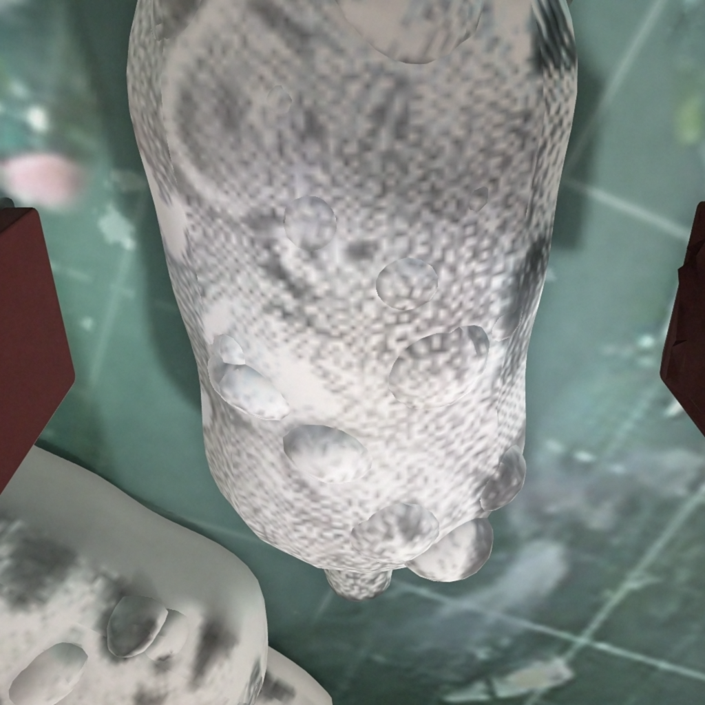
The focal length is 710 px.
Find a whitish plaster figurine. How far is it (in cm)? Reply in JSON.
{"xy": [283, 180], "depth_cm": 6.0}
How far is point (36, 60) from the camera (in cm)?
8.5
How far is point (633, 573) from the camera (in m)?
0.127
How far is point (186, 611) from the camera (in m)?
0.108
